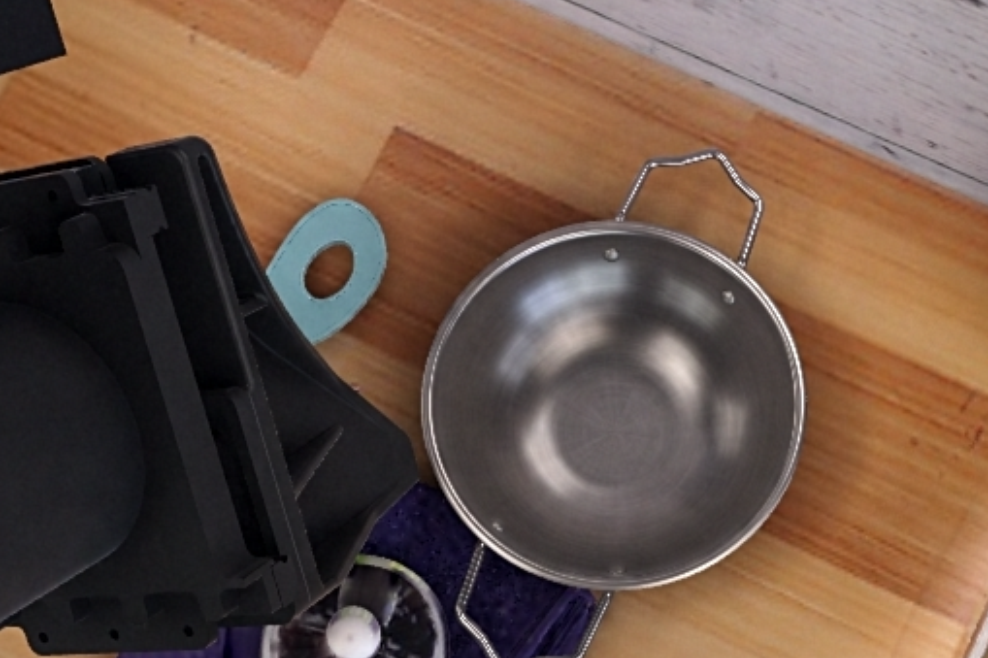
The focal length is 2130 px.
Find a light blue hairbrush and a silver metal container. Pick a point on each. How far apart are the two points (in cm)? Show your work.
Light blue hairbrush: at (323, 228), depth ≈ 58.8 cm
Silver metal container: at (585, 338), depth ≈ 57.7 cm
Offset in the image plane ≈ 7.9 cm
Depth offset = 58.8 - 57.7 = 1.1 cm
Straight-line distance = √(offset in the image plane² + depth offset²) = √(7.9² + 1.1²) = 8.0 cm
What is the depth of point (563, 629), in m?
0.55
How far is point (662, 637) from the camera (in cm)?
55.8
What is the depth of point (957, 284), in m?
0.59
